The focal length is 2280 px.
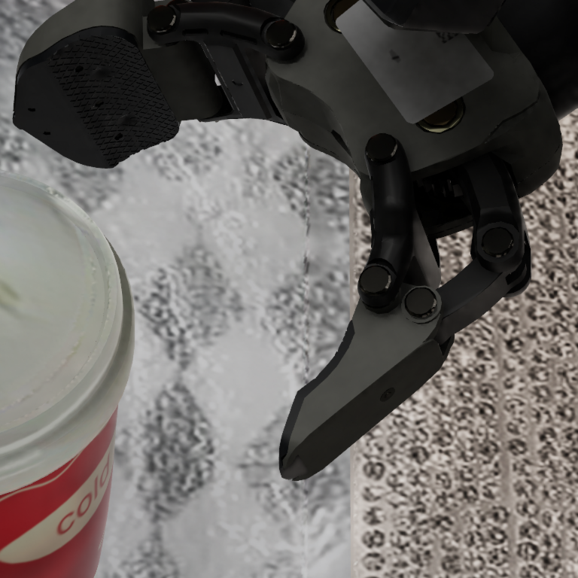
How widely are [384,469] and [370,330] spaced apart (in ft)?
0.324

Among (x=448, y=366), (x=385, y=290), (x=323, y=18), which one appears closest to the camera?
(x=385, y=290)

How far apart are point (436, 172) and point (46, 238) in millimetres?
97

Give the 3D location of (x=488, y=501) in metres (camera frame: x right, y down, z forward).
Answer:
(0.056, 0.059, 0.636)

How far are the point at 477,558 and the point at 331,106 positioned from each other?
0.138m

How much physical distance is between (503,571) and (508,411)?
5.2 centimetres

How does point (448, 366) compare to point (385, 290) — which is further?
point (448, 366)

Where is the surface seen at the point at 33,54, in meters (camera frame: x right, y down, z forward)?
(-0.066, -0.060, 0.585)

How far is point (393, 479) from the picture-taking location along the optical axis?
2.095 ft

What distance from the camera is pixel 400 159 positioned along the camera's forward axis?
1.812ft

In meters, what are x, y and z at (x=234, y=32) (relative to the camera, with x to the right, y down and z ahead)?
(-0.014, -0.065, 0.580)

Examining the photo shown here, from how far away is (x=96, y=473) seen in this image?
22.41 inches

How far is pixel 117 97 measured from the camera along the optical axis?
0.610 m

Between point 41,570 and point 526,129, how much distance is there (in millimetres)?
166

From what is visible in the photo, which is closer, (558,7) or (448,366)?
(558,7)

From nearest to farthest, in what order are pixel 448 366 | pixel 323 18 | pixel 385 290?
pixel 385 290
pixel 323 18
pixel 448 366

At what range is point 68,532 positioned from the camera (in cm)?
57.4

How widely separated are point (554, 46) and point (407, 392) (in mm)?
94

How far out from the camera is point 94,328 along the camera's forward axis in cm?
53.7

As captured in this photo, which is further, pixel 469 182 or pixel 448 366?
pixel 448 366

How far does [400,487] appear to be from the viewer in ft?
2.090

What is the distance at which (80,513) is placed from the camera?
57.4 centimetres

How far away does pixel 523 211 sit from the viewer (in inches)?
27.38
